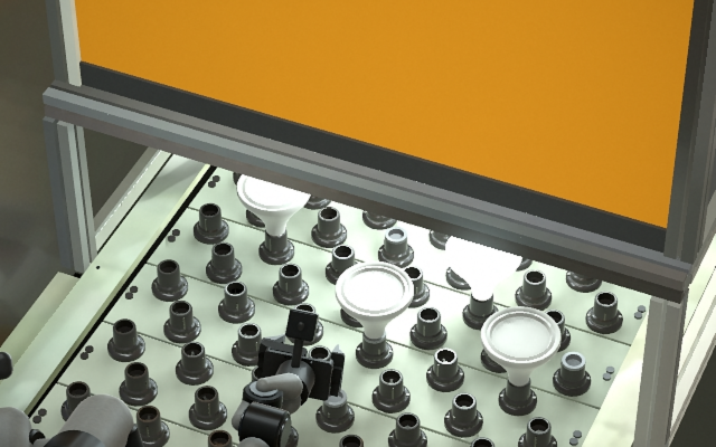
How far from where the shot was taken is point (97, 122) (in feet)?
11.623

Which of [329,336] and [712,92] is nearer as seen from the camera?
[712,92]

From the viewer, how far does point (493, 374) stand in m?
3.622

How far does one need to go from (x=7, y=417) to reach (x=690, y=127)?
98.6 centimetres

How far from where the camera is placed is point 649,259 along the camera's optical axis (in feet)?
10.770

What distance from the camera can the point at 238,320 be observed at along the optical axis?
12.131 ft

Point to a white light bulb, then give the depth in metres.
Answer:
[521,348], 3.461 metres

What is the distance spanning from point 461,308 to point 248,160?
19.09 inches

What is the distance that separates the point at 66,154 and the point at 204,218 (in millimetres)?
306

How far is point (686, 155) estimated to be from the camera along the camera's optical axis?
123.89 inches

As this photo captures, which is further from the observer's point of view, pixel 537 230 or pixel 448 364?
pixel 448 364

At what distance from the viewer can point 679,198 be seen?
10.504 ft

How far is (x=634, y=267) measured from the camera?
128.66 inches

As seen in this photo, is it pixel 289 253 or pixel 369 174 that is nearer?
pixel 369 174

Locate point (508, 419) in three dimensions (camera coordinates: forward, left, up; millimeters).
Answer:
(3549, -231, -302)

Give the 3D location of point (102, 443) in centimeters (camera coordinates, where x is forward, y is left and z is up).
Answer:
(290.7, 32.2, -27.7)

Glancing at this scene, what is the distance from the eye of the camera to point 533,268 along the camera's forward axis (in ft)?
12.439

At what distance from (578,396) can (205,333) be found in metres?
0.603
